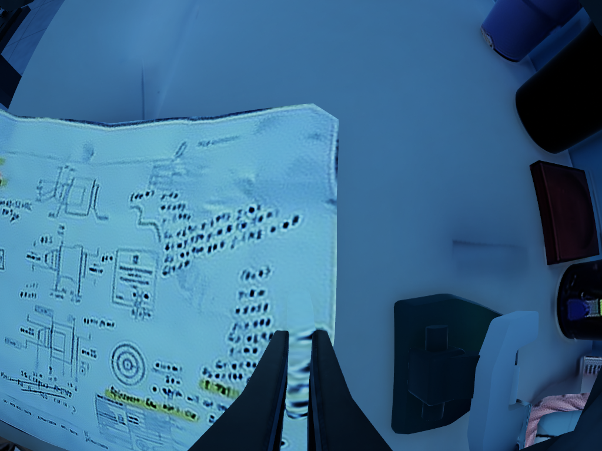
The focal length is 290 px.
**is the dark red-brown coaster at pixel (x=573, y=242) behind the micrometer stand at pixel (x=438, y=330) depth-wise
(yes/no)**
Yes.

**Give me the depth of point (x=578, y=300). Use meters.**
0.18 m, roughly.

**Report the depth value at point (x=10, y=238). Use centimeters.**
Maybe 12 cm.

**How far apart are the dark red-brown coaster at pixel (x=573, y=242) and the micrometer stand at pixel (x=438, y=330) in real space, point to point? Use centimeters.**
That's roughly 20 cm.

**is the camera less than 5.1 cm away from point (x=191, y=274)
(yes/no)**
No.

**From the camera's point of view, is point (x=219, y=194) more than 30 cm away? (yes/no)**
No.

